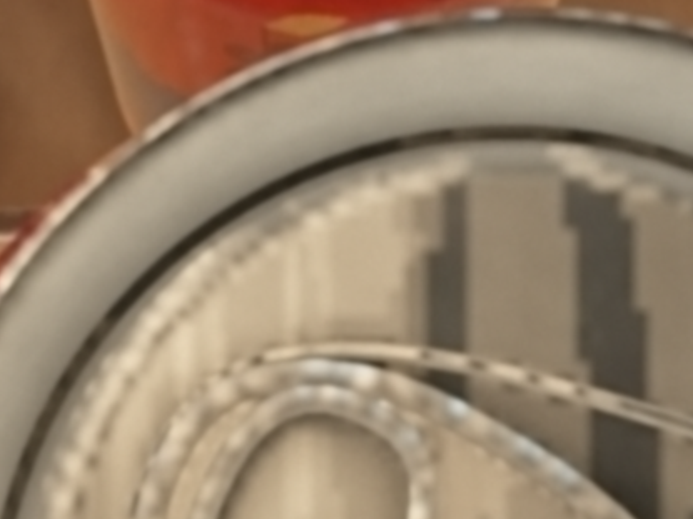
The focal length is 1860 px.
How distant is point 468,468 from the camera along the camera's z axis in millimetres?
80

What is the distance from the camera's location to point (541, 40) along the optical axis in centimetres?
8.3

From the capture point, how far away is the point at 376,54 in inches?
3.23

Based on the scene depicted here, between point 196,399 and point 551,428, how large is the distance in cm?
1.6

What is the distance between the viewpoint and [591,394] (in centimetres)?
8.1

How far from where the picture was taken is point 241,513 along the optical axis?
80 millimetres

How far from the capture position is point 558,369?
0.269 ft

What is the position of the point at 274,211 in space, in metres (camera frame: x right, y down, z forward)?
(-0.003, -0.002, 0.084)

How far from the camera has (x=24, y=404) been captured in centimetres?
8.2

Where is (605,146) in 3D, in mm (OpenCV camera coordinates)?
(12, -5, 88)

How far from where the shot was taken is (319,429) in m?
0.081

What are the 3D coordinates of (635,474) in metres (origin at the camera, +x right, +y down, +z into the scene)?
(0.012, 0.009, 0.081)

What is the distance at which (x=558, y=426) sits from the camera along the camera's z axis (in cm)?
8.1
